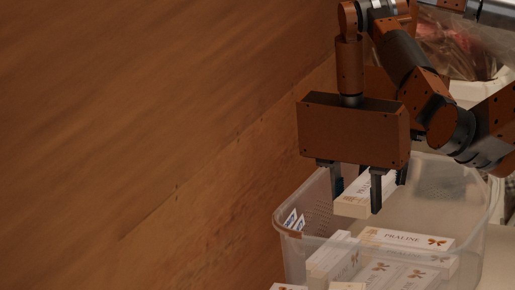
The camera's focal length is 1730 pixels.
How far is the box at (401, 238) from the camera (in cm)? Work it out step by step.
True size ≈ 15.7 cm
Edge pixels: (359, 234), (455, 244)
Apparent size = √((455 - 359)² + (244 - 234)²) = 97 px
Distance from the camera = focal length · true size / apparent size = 1730 · 15.7 / 97 = 280.0 cm
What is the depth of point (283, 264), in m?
2.602
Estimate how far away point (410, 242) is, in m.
2.769
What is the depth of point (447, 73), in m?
2.833
